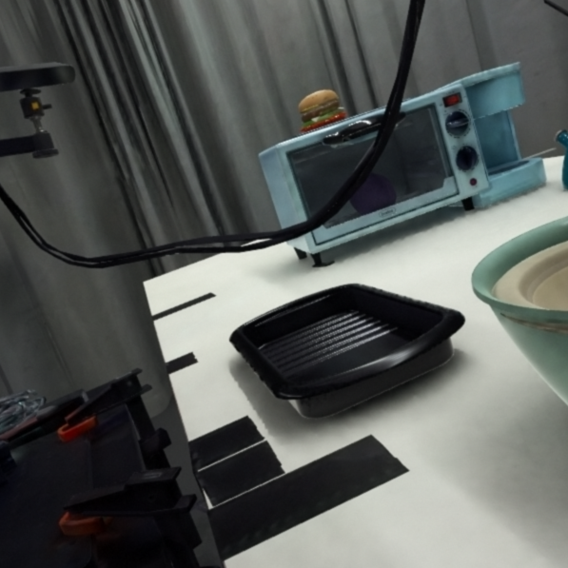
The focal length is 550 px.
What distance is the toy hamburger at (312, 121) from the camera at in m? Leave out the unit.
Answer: 0.90
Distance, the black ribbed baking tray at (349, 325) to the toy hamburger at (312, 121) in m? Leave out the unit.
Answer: 0.47
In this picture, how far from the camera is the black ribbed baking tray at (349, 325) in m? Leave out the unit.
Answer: 0.55
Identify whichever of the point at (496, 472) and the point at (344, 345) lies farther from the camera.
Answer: point at (344, 345)
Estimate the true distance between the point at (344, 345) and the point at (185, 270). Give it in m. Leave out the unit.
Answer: 0.94
